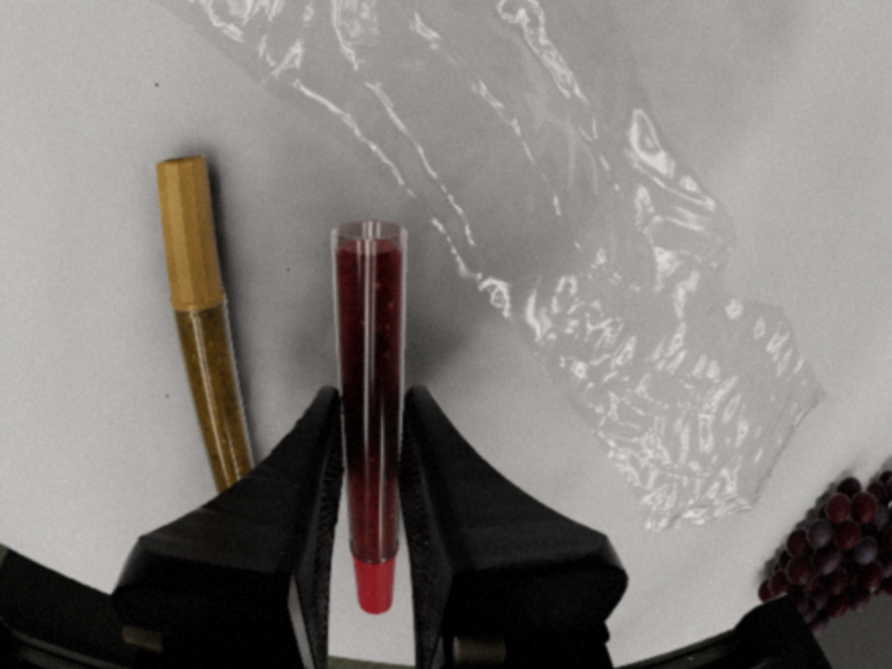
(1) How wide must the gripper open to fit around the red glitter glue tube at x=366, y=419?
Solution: 14 millimeters or so.
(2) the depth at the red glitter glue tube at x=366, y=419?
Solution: It's about 101 millimeters away.
